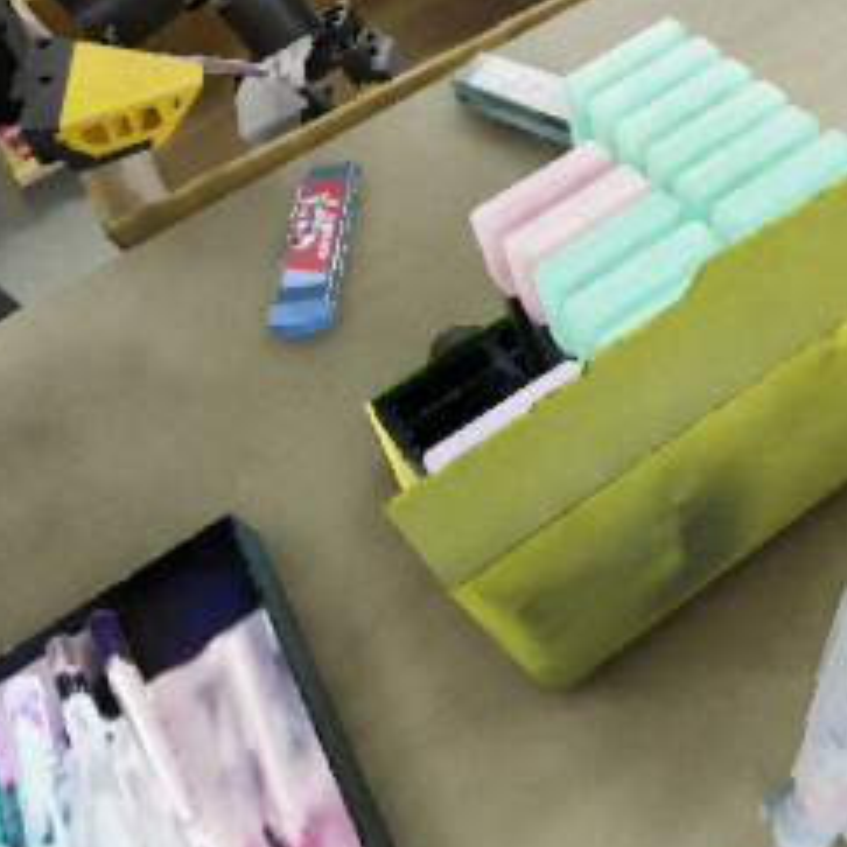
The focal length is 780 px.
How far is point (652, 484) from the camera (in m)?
0.192
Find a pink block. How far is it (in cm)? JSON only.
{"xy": [586, 211], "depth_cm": 21.6}
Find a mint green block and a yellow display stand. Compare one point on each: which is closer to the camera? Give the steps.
Mint green block: pixel (610, 64), depth ≈ 24.8 cm
Yellow display stand: pixel (649, 449), depth ≈ 17.7 cm
Compare the depths: 17.7 < 24.8
Closer: yellow display stand
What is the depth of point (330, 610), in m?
0.303
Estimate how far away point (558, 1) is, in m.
0.491
